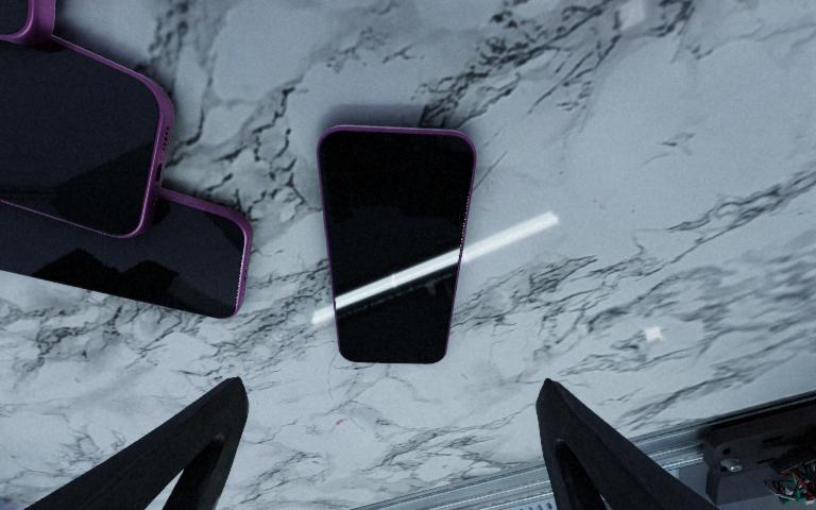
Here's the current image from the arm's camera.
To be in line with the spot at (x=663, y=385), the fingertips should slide twenty-one centimetres to the right.
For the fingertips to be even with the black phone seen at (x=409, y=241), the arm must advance seven centimetres.
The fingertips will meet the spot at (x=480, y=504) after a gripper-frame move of nine centimetres to the right, thirty-two centimetres down and nine centimetres forward.
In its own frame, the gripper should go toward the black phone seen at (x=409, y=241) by one centimetre to the right and two centimetres up.
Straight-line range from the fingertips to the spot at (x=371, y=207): eight centimetres.
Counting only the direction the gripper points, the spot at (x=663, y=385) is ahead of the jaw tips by nine centimetres.
